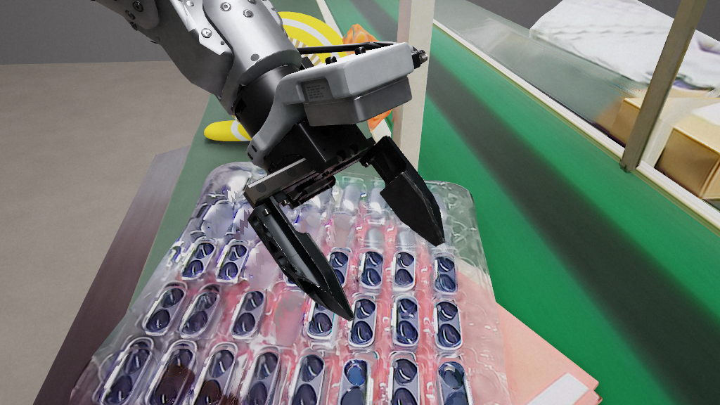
1. Could you check which is nearer to the camera, the surface at column 462, row 367 or the surface at column 712, row 335? Tell me briefly.
The surface at column 462, row 367 is nearer.
2. From this vantage point, how far off is the surface at column 577, row 178? Tell me briefly.
About 77.0 centimetres.
3. How far does the camera sit from the surface at column 698, row 341? Tell me briefly.
Depth: 47.6 centimetres.
